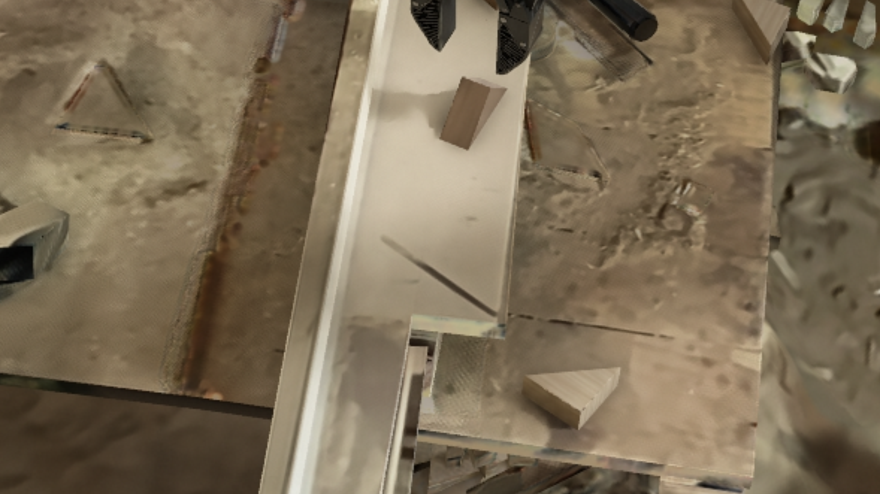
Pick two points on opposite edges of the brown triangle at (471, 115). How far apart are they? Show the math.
True size: about 5.7 cm
Opposite edges: (459, 147), (485, 80)
Apparent size = sqrt((485 - 459)^2 + (147 - 80)^2) = 72 px
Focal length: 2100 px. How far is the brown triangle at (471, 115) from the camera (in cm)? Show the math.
Depth = focal length * true size / apparent size = 2100 * 5.7 / 72 = 166.2 cm
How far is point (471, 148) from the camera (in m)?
1.570
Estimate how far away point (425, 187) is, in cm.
154.4
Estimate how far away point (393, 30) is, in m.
1.646
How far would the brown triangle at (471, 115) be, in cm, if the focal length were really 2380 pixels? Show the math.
Depth = focal length * true size / apparent size = 2380 * 5.7 / 72 = 188.4 cm
